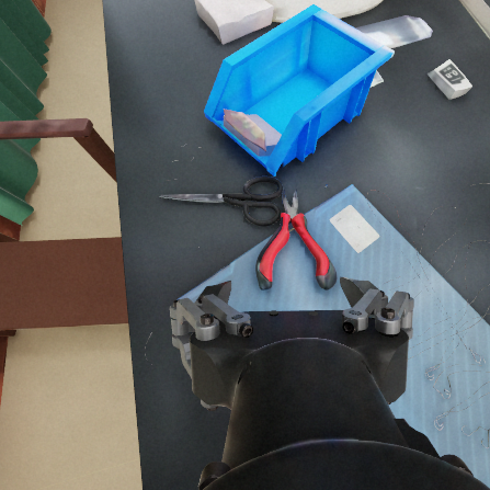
Measured from the fingertips, point x=245, y=79 is 9.9in away.
To line the gripper up with the blue plastic crate at x=316, y=84, it should move 2.0in to the right and 9.0in up.
Seen from the wrist camera, the red handled pliers at x=262, y=269 is offset from the fingertips by 0.8in to the left.
The along-axis distance from the fingertips to the blue plastic crate at x=316, y=84 works out to 7.5in.
